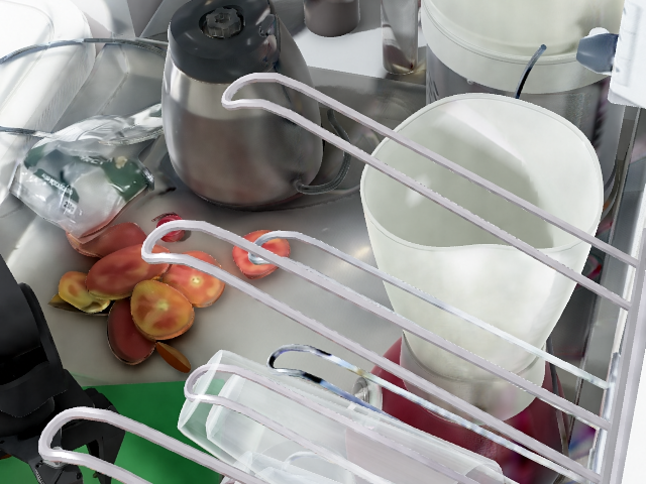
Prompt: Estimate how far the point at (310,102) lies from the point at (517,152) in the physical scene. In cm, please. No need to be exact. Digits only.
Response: 43

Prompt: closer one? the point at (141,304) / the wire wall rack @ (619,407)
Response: wire wall rack @ (619,407)

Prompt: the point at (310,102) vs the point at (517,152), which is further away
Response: point at (310,102)

